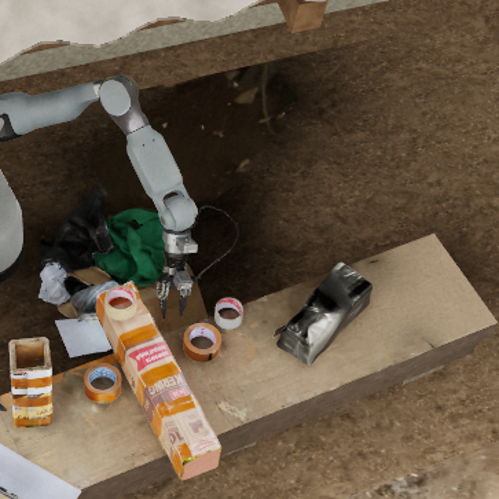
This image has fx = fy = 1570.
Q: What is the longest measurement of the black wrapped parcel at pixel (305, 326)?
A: about 1.0 ft
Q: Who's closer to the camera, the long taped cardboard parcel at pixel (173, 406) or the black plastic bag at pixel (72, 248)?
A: the long taped cardboard parcel
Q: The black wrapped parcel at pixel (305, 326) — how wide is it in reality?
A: about 0.4 ft
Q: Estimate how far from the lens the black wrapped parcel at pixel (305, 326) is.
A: about 14.5 ft
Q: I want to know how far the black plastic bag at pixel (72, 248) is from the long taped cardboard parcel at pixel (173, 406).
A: about 3.0 ft
